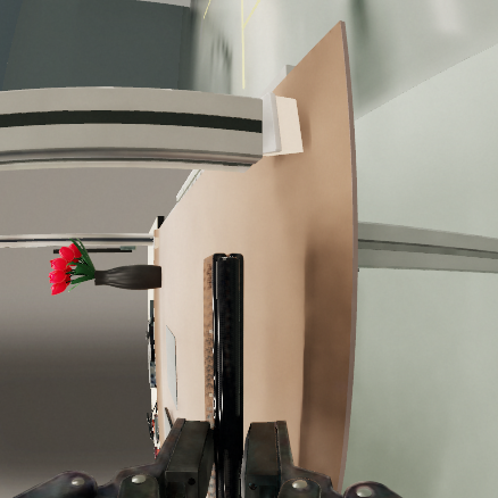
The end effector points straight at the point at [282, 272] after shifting 26 millimeters right and 72 millimeters up.
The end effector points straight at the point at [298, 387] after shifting 35 millimeters right and 7 millimeters up.
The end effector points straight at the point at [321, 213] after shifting 43 millimeters right and 103 millimeters up.
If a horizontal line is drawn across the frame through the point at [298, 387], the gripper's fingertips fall below it.
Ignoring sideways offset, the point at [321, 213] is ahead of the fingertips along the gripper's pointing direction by 36 millimeters.
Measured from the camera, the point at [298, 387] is 219 millimeters away.
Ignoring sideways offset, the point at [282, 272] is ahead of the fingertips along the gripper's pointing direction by 84 millimeters.
